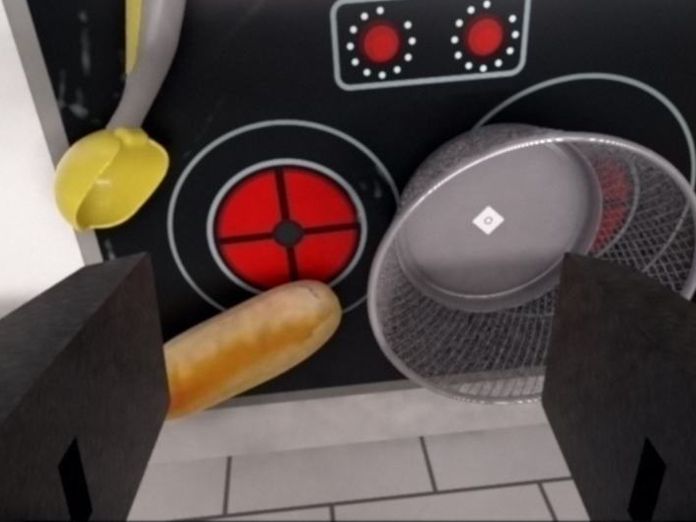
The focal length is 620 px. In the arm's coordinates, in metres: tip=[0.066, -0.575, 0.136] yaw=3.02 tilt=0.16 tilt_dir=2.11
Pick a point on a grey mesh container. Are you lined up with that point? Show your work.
Grey mesh container: at (499, 190)
Going straight down, the gripper lands at: (307, 57)
Error right in the image ≈ 0.081 m
Error up in the image ≈ -0.058 m
Image right, in the arm's axes = (cos(yaw), sin(yaw)) = (cos(3.02), sin(3.02)) = (-0.993, 0.121)
Image up, in the arm's axes = (-sin(yaw), cos(yaw)) = (-0.121, -0.993)
Move = error right × image right + error up × image up = 0.081 × (-0.993, 0.121) + (-0.058) × (-0.121, -0.993) = (-0.073, 0.067) m
Goal = tip + move = (0.066, -0.575) + (-0.073, 0.067) = (-0.007, -0.508) m
Distance to move = √((-0.073)² + 0.067²) = 0.099 m
Lined up (within 0.02 m)? 0.099 ≥ 0.02, so no
